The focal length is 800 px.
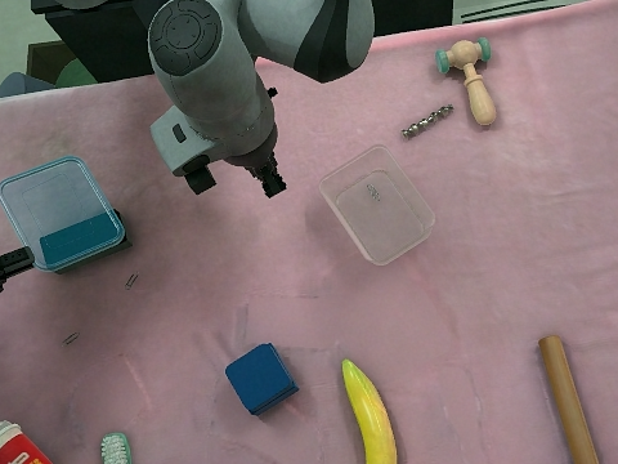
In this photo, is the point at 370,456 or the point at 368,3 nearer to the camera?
the point at 368,3

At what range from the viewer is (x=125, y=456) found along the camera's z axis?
40.59 inches

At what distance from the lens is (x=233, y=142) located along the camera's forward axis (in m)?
0.825

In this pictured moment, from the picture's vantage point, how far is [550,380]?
0.974m

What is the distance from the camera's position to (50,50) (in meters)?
1.857

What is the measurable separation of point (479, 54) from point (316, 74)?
1.425 ft

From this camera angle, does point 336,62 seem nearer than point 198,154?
Yes

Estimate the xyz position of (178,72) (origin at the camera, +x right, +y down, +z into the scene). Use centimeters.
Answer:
(-11.5, -14.0, 71.0)

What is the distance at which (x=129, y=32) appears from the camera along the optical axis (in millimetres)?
1318

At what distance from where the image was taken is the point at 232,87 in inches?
29.18

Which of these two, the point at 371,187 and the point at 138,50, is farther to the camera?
the point at 138,50

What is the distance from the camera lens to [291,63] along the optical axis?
0.769 metres

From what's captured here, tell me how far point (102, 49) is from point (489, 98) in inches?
26.21

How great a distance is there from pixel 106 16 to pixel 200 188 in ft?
1.748

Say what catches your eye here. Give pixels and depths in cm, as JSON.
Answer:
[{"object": "clear plastic container", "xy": [353, 208], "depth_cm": 109.3}, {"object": "brown wooden rolling pin", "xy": [585, 445], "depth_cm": 93.5}, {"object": "blue box", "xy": [262, 382], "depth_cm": 98.3}, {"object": "yellow banana", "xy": [376, 451], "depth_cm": 95.9}]

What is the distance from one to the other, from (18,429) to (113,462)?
129 mm

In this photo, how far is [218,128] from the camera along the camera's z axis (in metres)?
0.800

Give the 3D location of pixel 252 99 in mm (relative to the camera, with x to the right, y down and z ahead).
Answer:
(-55, -131, 796)
